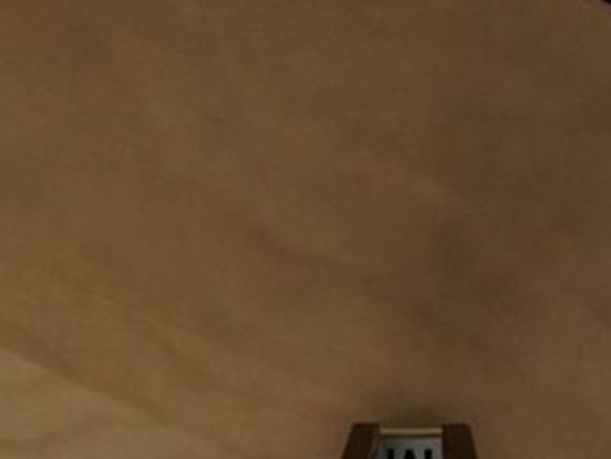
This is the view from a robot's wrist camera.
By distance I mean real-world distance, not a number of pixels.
Query: Find the distance between the spot at pixel column 44, row 404 and the spot at pixel column 212, row 328.
Result: 0.048 m.
Query: From where this photo was taken, how far away is the spot at pixel column 212, row 328?
Result: 0.188 m.
Query: So how far away from us is the spot at pixel column 592, row 456 in this picture?
Result: 0.173 m.
Query: Quick one: depth of the spot at pixel column 44, row 404?
Result: 0.196 m.
Query: Estimate depth: the spot at pixel column 341, row 440.
Result: 0.184 m.
Query: Checking: how far is the spot at pixel column 324, row 339 from my camera right now?
Result: 0.184 m.
Query: what is distance of the spot at pixel column 575, row 208 to the camera
Result: 0.172 m.
